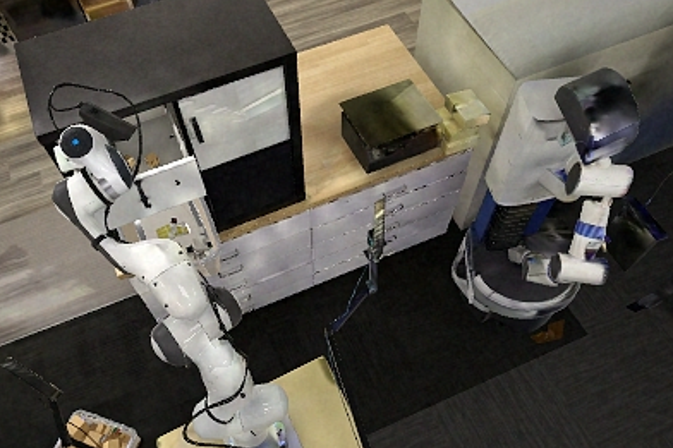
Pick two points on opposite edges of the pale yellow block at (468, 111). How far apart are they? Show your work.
Actual span ≈ 17.3 cm
Edge pixels: (454, 92), (479, 125)
Apparent span = sqrt((479 - 454)^2 + (125 - 92)^2) = 41 px
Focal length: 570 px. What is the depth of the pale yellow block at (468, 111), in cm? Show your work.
Distance from the camera = focal length * actual span / apparent span = 570 * 17.3 / 41 = 240.5 cm
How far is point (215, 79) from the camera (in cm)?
162.2
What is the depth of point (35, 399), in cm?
280.8
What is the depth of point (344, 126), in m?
2.38
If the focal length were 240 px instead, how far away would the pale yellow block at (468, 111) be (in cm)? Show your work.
Distance from the camera = focal length * actual span / apparent span = 240 * 17.3 / 41 = 101.3 cm
